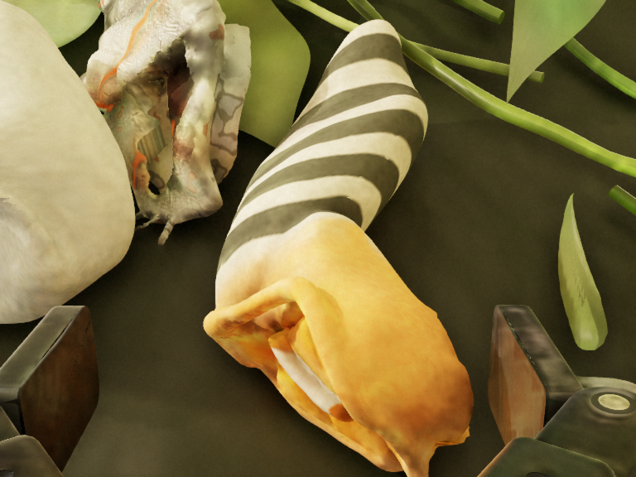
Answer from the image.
How far back from the lens is the green plant at x=559, y=24?
Answer: The depth is 0.167 m.
Estimate the distance from the camera to the spot at pixel x=125, y=79.
Answer: 0.206 m, roughly.
Which is at less depth: the spot at pixel x=546, y=420 or the spot at pixel x=544, y=325?
Answer: The spot at pixel x=546, y=420 sits closer.
Of the two, the spot at pixel x=4, y=339 and the spot at pixel x=600, y=397, which one is farther back?
Answer: The spot at pixel x=4, y=339, by depth.
depth of the spot at pixel x=556, y=280
Answer: Approximately 0.197 m.
how far is it the spot at pixel x=125, y=79 to the green plant at x=559, y=24
Answer: 0.113 m
Tell me how far into the scene the spot at pixel x=484, y=250 sits, measured from the camera.
Answer: It's about 0.203 m away.
